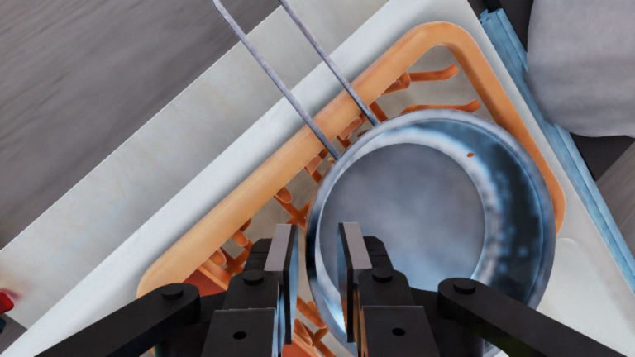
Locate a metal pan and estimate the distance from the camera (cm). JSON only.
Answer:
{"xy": [477, 219], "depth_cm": 20.8}

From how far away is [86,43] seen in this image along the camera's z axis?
23.7 centimetres

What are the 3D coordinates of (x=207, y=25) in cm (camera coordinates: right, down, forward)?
(-5.8, -8.2, 25.5)

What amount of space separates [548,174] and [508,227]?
2.8cm

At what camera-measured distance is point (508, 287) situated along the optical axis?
19.6cm

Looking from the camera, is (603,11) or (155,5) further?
(603,11)

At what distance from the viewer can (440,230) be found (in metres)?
0.20

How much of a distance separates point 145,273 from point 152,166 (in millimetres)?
109

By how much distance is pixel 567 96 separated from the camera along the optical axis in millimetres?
303

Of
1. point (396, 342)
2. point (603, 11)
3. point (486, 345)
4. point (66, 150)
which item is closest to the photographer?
point (396, 342)

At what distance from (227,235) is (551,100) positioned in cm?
25.0

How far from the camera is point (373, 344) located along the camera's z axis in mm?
83

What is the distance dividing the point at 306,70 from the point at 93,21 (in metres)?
0.11

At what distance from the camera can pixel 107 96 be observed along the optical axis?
0.24m

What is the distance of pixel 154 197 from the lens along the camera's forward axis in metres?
0.26

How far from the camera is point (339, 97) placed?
0.17m

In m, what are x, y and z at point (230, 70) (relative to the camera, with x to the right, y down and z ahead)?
(-0.047, -0.059, 0.260)

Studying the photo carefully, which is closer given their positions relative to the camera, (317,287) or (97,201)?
(317,287)
